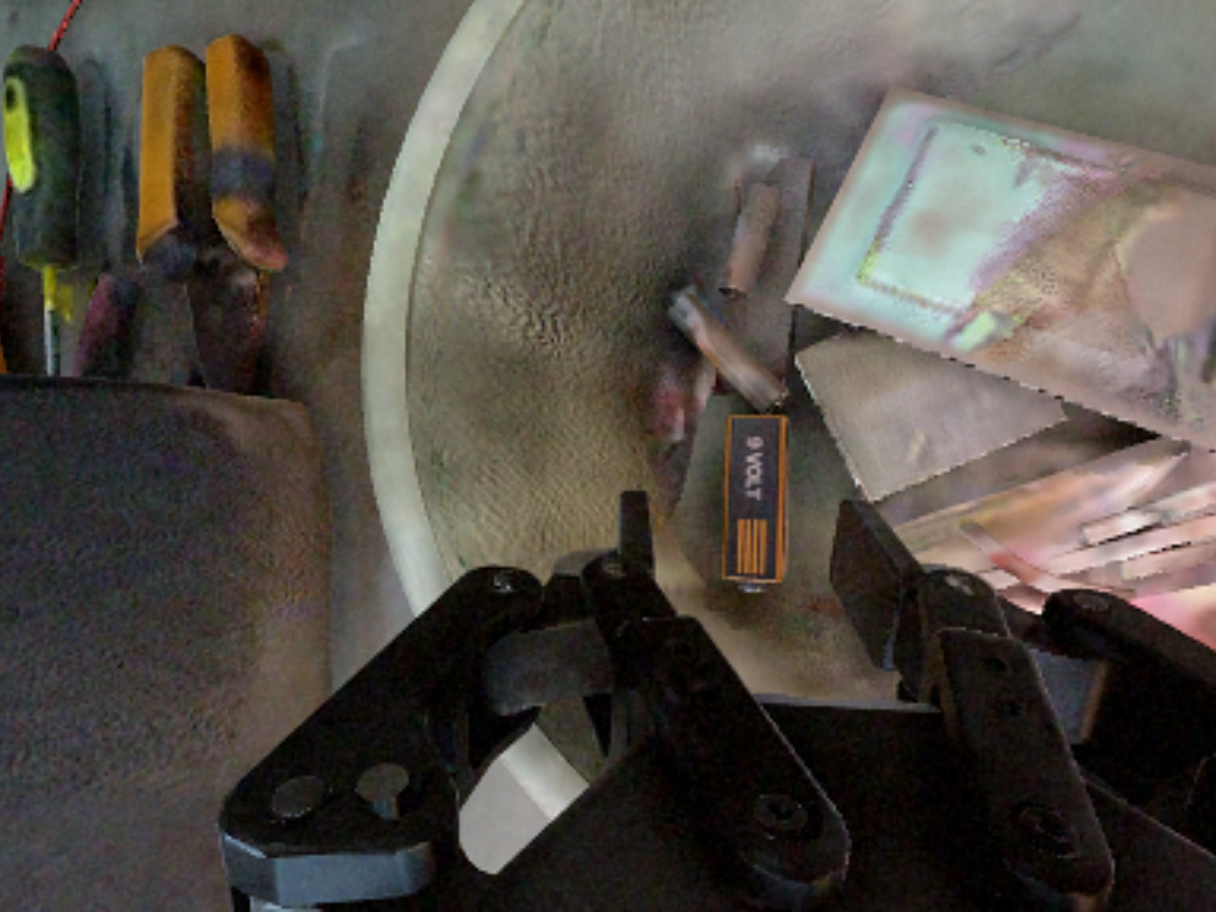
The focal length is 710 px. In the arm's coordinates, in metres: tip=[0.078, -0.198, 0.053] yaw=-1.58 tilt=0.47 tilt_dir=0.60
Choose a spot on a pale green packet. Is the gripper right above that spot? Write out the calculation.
Pale green packet: pixel (1024, 296)
Spot straight below the gripper: (748, 524)
Gap right in the image ≈ 0.064 m
Gap up in the image ≈ 0.061 m
Image right, in the arm's axes = (cos(yaw), sin(yaw)) = (cos(-1.58), sin(-1.58)) = (-0.009, -1.000)
Image up, in the arm's axes = (-sin(yaw), cos(yaw)) = (1.000, -0.009)
Move = gap right × image right + gap up × image up = 0.064 × (-0.009, -1.000) + 0.061 × (1.000, -0.009) = (0.060, -0.065) m
Goal = tip + move = (0.078, -0.198) + (0.060, -0.065) = (0.138, -0.263) m
Length of the move = √(0.060² + (-0.065)²) = 0.088 m
Lined up (within 0.02 m)? 0.088 ≥ 0.02, so no
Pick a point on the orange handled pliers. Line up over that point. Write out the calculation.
Orange handled pliers: pixel (185, 144)
Spot straight below the gripper: (748, 524)
Gap right in the image ≈ -0.218 m
Gap up in the image ≈ 0.130 m
Image right, in the arm's axes = (cos(yaw), sin(yaw)) = (cos(-1.58), sin(-1.58)) = (-0.009, -1.000)
Image up, in the arm's axes = (-sin(yaw), cos(yaw)) = (1.000, -0.009)
Move = gap right × image right + gap up × image up = -0.218 × (-0.009, -1.000) + 0.130 × (1.000, -0.009) = (0.132, 0.217) m
Goal = tip + move = (0.078, -0.198) + (0.132, 0.217) = (0.210, 0.019) m
Length of the move = √(0.132² + 0.217²) = 0.254 m
Lined up before the move (within 0.02 m)? 0.254 ≥ 0.02, so no
